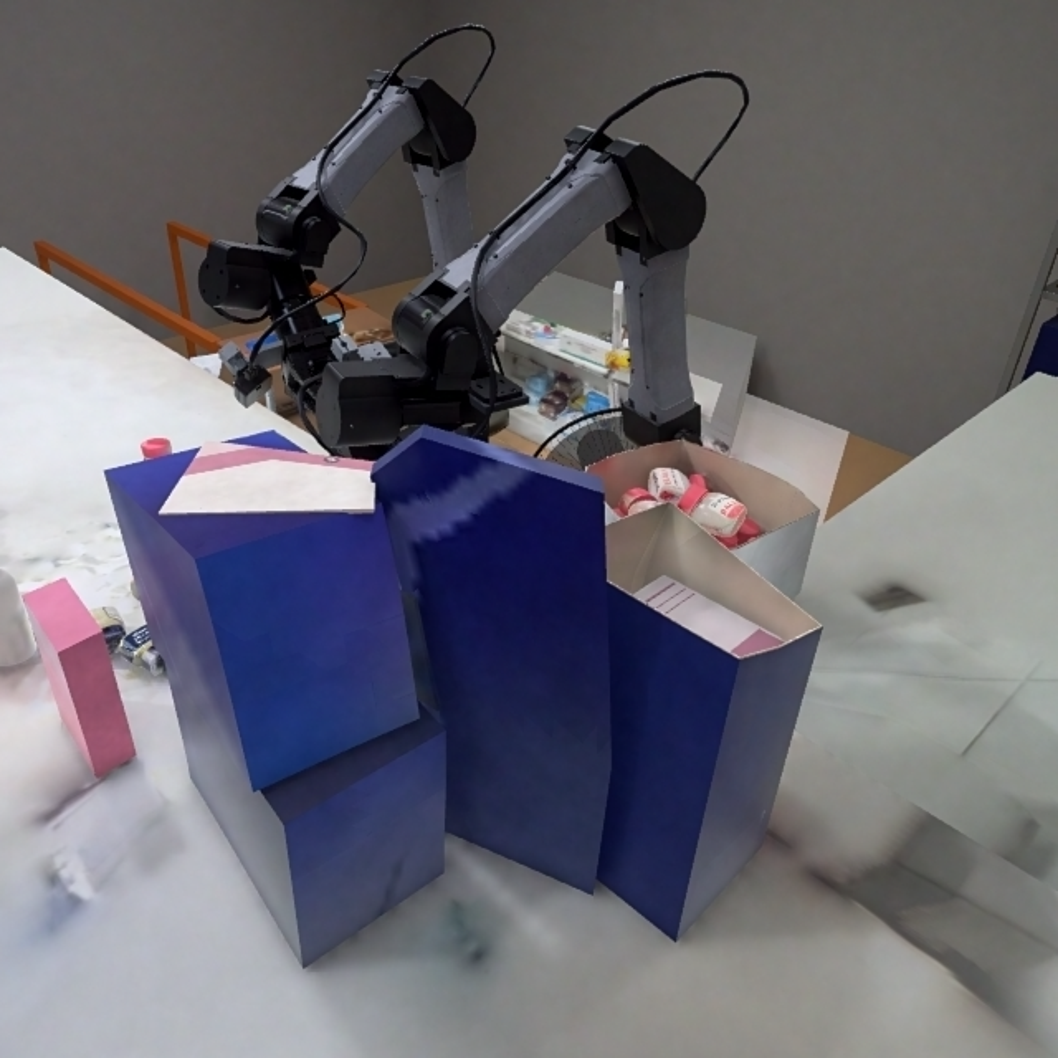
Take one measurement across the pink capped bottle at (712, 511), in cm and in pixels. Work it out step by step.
Real size ~ 4.0 cm
Endpoints: (697, 504), (740, 525)
Size in pixels = sqrt((740 - 697)**2 + (525 - 504)**2) = 48 px
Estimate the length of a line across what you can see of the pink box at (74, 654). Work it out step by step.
Real size ~ 16.2 cm
Endpoints: (52, 582), (111, 770)
Size in pixels = sqrt((111 - 52)**2 + (770 - 582)**2) = 197 px
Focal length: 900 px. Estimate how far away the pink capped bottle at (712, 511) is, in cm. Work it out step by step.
Distance from the camera = focal length * real size / size in pixels = 900 * 4.0 / 48 = 75.0 cm
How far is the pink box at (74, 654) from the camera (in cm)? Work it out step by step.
Distance from the camera = focal length * real size / size in pixels = 900 * 16.2 / 197 = 74.0 cm
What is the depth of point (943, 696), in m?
0.974
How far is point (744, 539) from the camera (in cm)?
78.5
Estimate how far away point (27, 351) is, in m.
1.470
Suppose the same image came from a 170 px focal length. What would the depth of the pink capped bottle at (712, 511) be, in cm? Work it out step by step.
Distance from the camera = focal length * real size / size in pixels = 170 * 4.0 / 48 = 14.2 cm
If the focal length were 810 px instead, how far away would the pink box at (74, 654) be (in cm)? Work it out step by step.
Distance from the camera = focal length * real size / size in pixels = 810 * 16.2 / 197 = 66.6 cm
